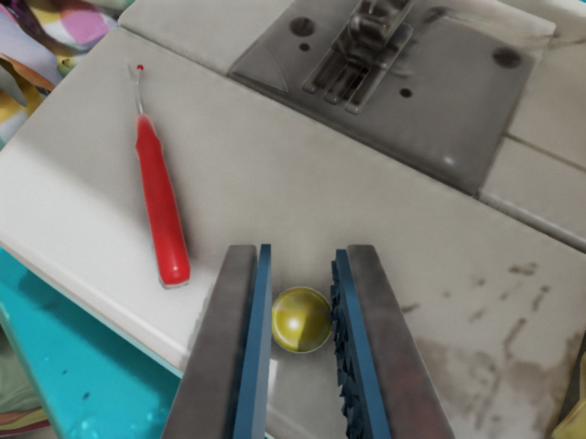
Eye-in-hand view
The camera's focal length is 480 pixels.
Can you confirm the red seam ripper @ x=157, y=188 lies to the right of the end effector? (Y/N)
N.
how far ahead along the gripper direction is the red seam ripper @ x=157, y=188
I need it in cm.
~3.2 cm.
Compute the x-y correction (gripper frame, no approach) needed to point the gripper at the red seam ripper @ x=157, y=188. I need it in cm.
Left 3.8 cm, up 1.2 cm.
